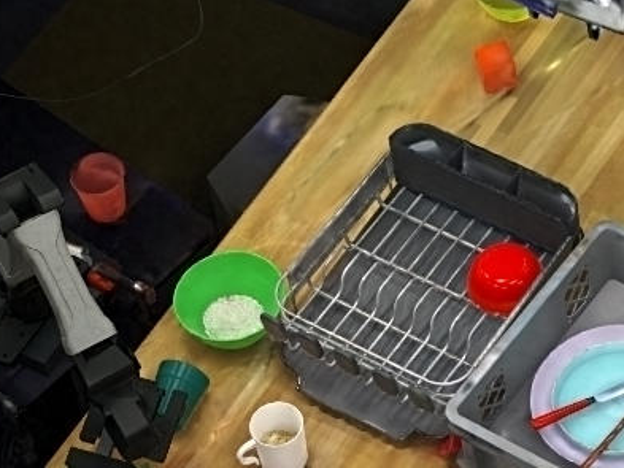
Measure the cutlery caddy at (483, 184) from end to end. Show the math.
Real size: about 30.8 cm
Edges: (389, 141), (579, 229)
Size in pixels = sqrt((579 - 389)^2 + (229 - 141)^2) = 209 px
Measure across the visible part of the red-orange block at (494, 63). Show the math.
Real size: about 7.1 cm
Edges: (489, 44), (502, 90)
Size in pixels = sqrt((502 - 489)^2 + (90 - 44)^2) = 48 px
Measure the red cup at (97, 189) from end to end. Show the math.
Real size: about 10.1 cm
Edges: (97, 152), (97, 222)
Size in pixels = 222 - 152 = 70 px
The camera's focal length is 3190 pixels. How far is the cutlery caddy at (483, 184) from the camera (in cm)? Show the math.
Distance = focal length * real size / size in pixels = 3190 * 30.8 / 209 = 470.1 cm
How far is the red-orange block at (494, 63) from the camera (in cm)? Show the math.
Distance = focal length * real size / size in pixels = 3190 * 7.1 / 48 = 471.9 cm
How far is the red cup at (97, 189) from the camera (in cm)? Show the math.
Distance = focal length * real size / size in pixels = 3190 * 10.1 / 70 = 460.3 cm
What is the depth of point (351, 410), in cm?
438.6
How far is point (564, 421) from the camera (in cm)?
435.4
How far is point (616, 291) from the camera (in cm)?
449.4
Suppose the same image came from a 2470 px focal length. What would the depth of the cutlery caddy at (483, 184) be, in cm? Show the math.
Distance = focal length * real size / size in pixels = 2470 * 30.8 / 209 = 364.0 cm
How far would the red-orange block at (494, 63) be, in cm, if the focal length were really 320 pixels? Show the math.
Distance = focal length * real size / size in pixels = 320 * 7.1 / 48 = 47.3 cm
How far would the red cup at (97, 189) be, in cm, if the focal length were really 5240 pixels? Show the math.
Distance = focal length * real size / size in pixels = 5240 * 10.1 / 70 = 756.1 cm
